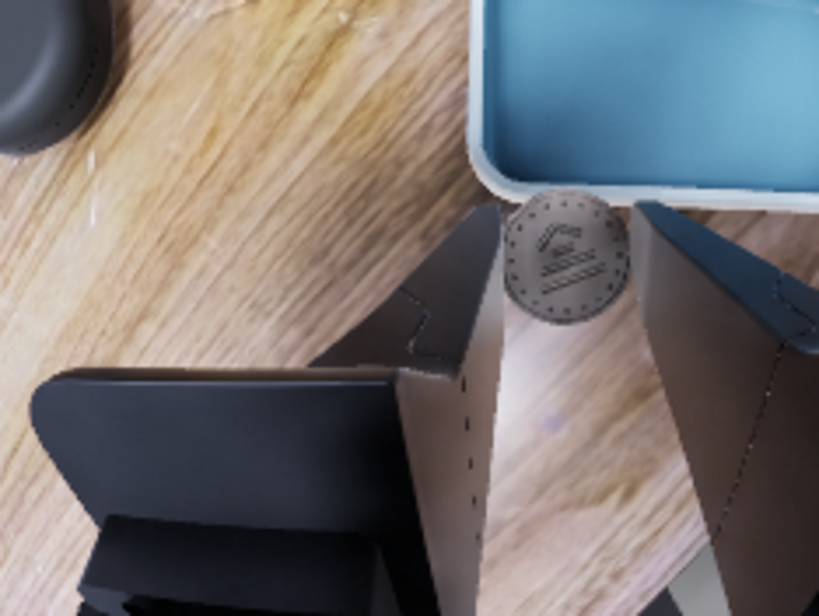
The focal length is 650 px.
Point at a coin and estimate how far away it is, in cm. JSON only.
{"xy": [579, 281], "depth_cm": 11.4}
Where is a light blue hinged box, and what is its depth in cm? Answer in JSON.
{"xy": [701, 5], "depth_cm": 17.9}
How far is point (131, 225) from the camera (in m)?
0.177
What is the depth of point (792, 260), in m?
0.182
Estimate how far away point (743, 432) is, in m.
0.071
